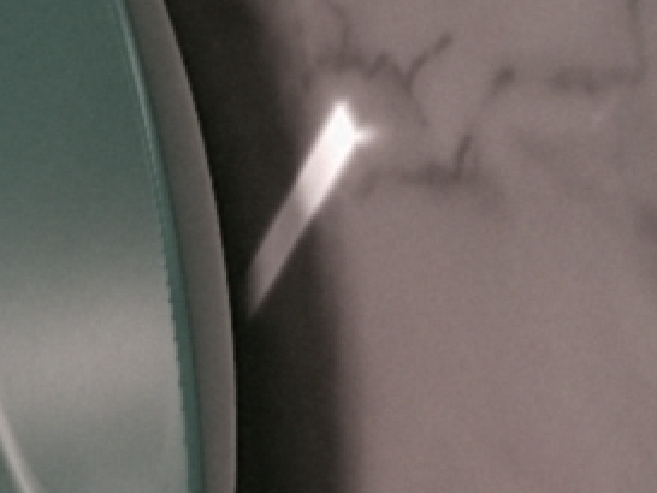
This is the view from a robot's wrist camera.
> In this picture, how far from the camera is the spot at x=155, y=54? Use meters. Digits only.
0.157
> Between the spot at x=217, y=484 and the spot at x=612, y=256, which is further from where the shot was taken?
spot at x=217, y=484
> Are the camera and the spot at x=605, y=390 separated by more than 0.067 m?
Yes.
> What depth does the camera see the spot at x=299, y=128 at? Use meters. Digits only.
0.172
> Is the spot at x=109, y=176 farther from the camera than the spot at x=328, y=119, or is it the other way around?
spot at x=109, y=176
> Can you measure the spot at x=328, y=119 to the spot at x=217, y=484? Use meters. Digits only.
0.040
> Give an estimate of the distance between the spot at x=612, y=256 and the spot at x=299, y=128. Use meters. Digits only.
0.051
